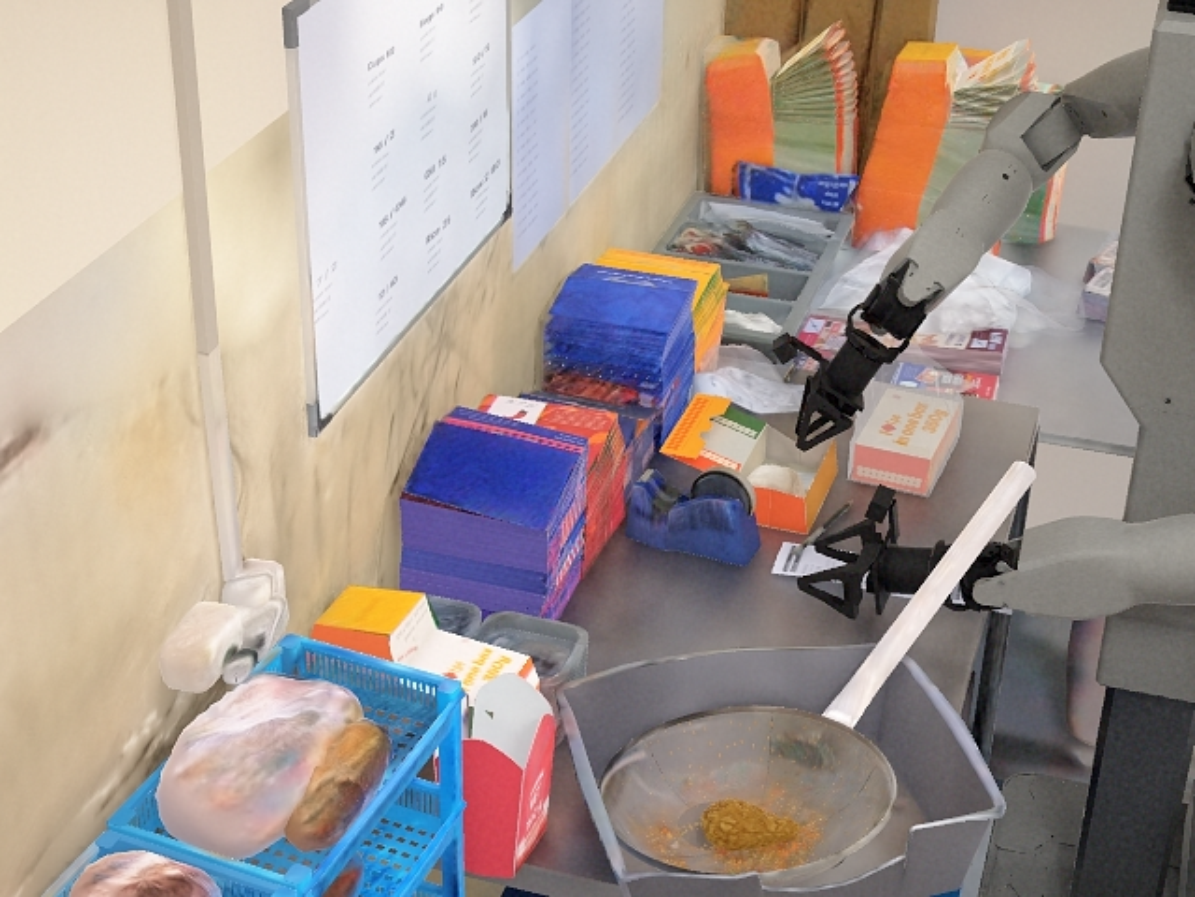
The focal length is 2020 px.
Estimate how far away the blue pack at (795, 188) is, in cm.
345.0
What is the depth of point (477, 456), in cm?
233.4
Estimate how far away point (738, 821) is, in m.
2.04
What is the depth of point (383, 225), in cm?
215.1
